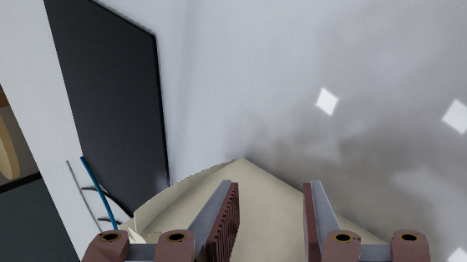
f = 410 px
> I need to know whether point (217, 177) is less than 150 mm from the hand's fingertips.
Yes.
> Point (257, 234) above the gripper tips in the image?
No.
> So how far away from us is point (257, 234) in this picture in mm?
195 mm.
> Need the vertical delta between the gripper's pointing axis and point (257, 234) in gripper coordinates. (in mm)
Down 20 mm.
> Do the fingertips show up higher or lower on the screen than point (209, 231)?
Higher.
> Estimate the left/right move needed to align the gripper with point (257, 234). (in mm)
Left 7 mm.
